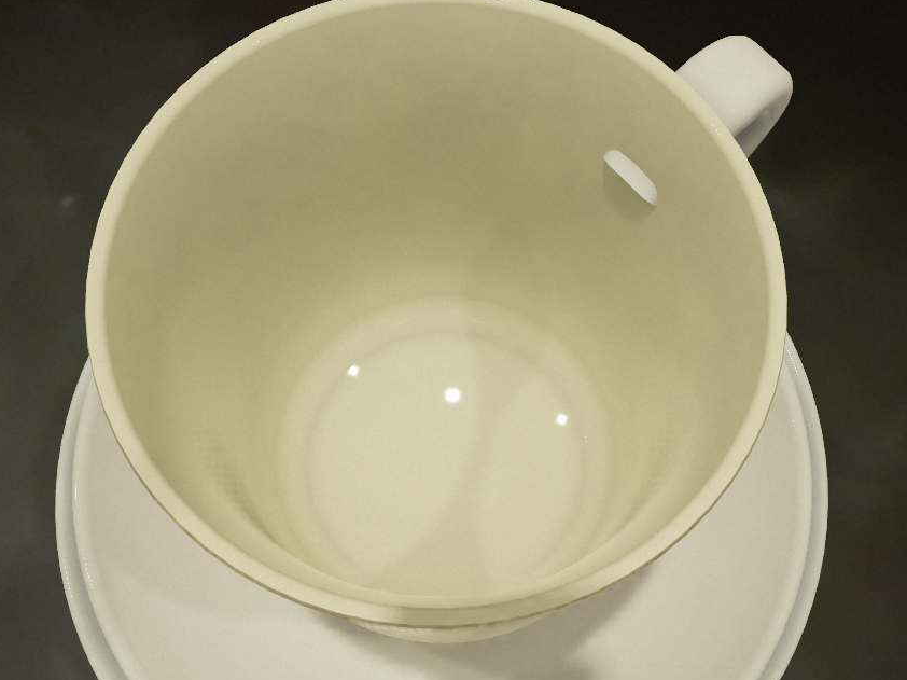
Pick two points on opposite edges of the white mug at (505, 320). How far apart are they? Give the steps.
True span ≈ 8.7 cm
Opposite edges: (85, 310), (786, 327)
Apparent span = √((786 - 85)² + (327 - 310)²) = 701 px
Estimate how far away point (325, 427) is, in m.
0.21
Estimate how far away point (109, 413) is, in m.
0.12
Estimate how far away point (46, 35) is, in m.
0.38
